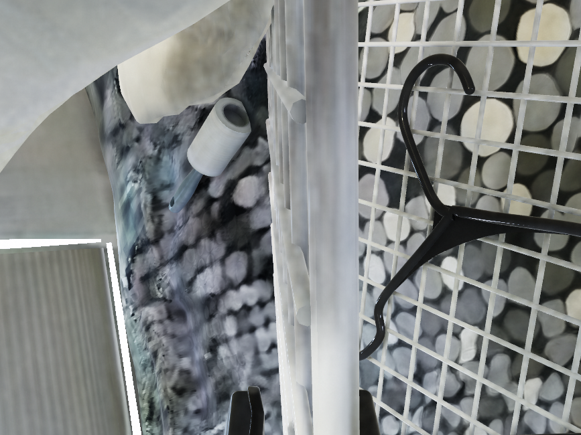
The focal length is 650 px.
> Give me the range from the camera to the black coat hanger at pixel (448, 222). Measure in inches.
Around 15.2 in.
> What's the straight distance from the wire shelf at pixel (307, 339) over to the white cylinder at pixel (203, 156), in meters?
It's about 0.818 m.
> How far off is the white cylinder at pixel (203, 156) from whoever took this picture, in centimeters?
91.8 cm or so.
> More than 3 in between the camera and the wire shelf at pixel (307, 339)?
yes
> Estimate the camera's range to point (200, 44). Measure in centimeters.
Depth: 19.4 cm.
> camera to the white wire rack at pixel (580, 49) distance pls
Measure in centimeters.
It's roughly 32.0 cm from the lens.
